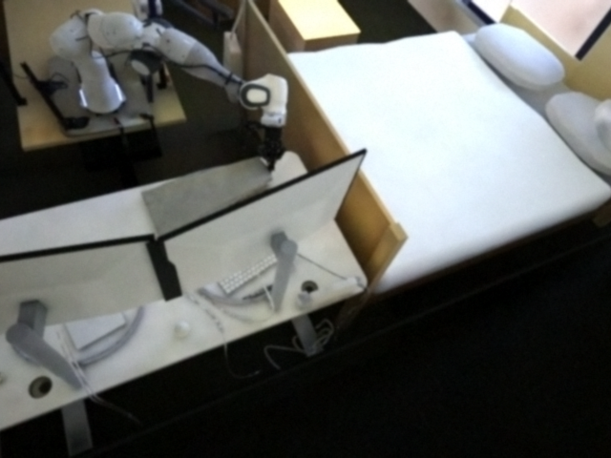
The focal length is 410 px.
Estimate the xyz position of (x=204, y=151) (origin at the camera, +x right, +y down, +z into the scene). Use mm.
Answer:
(-691, -533, 2804)

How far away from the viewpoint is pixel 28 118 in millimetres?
1792

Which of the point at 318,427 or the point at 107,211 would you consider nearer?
the point at 107,211

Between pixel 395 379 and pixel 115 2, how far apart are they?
2.594 m

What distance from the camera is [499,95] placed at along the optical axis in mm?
2594

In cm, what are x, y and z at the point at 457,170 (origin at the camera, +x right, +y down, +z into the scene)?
(80.1, -31.0, 218.1)

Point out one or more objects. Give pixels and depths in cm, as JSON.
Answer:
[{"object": "monitor", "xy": [220, 241], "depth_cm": 103.5}]

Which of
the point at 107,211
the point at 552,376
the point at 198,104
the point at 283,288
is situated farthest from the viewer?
the point at 198,104

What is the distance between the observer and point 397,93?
7.990ft

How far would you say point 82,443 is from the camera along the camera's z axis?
1772 mm

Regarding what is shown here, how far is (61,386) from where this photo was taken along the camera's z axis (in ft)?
4.020

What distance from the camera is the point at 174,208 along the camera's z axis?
61.58 inches

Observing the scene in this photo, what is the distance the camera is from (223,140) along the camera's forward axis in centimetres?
288.0

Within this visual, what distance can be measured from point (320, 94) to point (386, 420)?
1.771 m

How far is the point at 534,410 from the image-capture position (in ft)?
7.130

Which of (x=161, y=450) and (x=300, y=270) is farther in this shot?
(x=161, y=450)

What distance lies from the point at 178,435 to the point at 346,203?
51.34 inches

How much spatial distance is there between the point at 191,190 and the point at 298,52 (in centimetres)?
168.3
